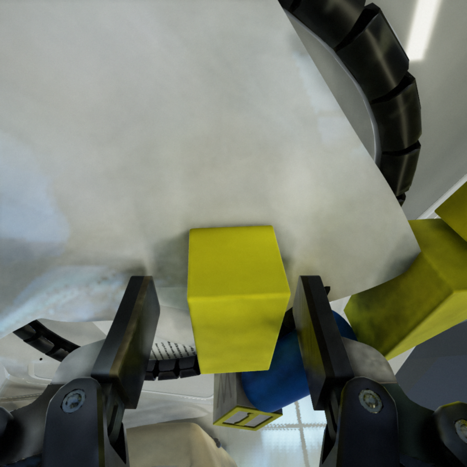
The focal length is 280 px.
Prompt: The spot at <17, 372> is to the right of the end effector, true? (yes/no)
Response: no

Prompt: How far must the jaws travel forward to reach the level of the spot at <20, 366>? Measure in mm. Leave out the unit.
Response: 13

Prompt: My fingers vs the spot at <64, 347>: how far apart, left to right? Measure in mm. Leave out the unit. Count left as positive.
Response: 86

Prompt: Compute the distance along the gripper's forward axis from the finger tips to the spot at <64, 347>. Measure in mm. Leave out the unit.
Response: 5

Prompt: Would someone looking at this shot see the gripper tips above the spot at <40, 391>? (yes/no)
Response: yes

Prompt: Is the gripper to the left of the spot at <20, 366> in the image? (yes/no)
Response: no

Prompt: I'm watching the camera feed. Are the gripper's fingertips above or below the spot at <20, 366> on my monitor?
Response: above

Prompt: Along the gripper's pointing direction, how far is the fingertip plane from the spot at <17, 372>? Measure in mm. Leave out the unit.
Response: 15

